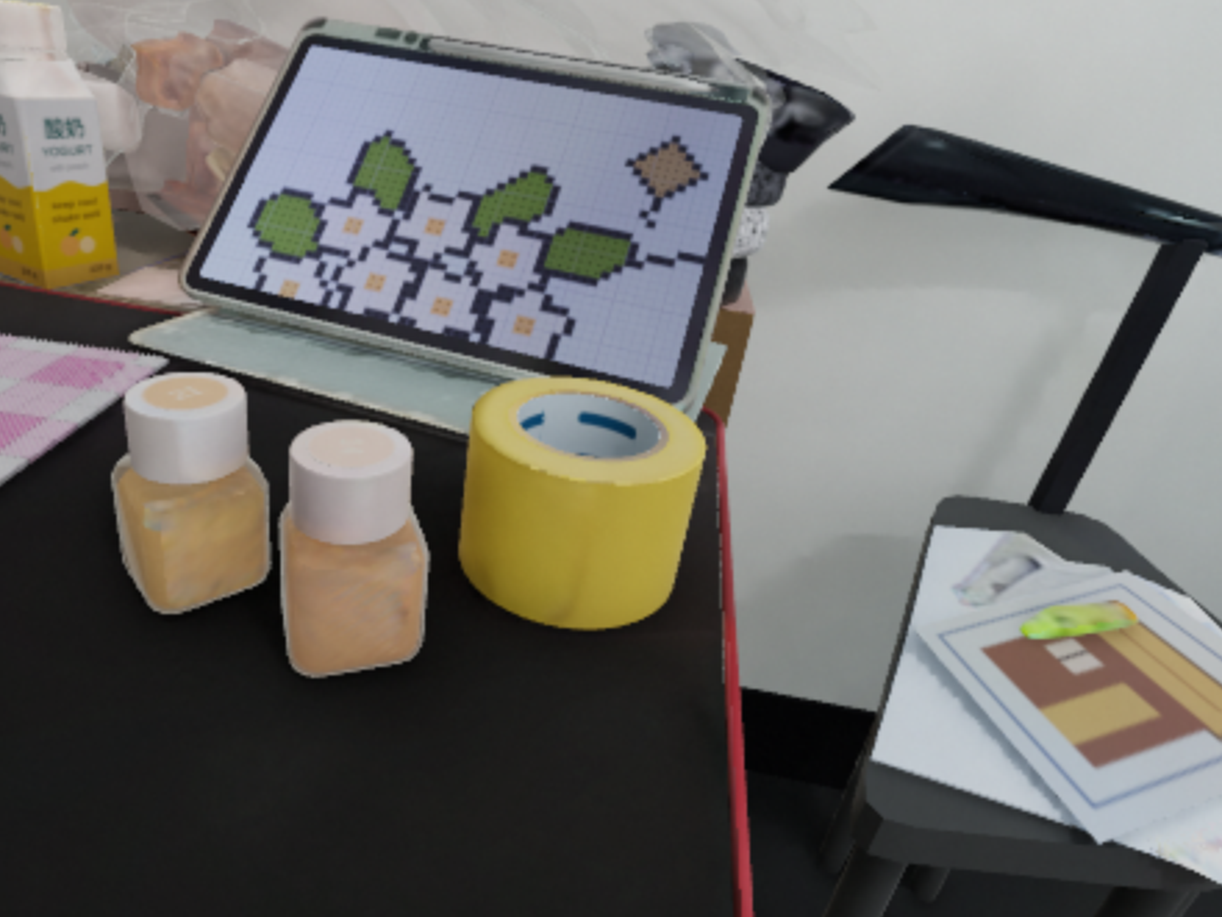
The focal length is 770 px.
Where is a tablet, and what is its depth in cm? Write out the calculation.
Location: (534, 220)
Edge pixels: (214, 197), (727, 278)
Span in the image = √((727 − 214)² + (278 − 197)²) = 519 px
True span ≈ 25.8 cm
Depth = focal length × true span / span in the image = 770 × 25.8 / 519 = 38.3 cm
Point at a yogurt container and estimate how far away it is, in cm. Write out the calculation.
Location: (56, 159)
Edge pixels: (24, 61), (56, 288)
Span in the image = √((56 − 24)² + (288 − 61)²) = 229 px
True span ≈ 11.3 cm
Depth = focal length × true span / span in the image = 770 × 11.3 / 229 = 38.0 cm
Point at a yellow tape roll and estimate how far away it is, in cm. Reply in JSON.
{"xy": [565, 518], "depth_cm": 20.1}
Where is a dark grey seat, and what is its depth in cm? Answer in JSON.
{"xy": [1137, 904], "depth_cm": 42.5}
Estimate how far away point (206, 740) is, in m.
0.172
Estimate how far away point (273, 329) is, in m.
0.385
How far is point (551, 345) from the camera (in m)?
0.345
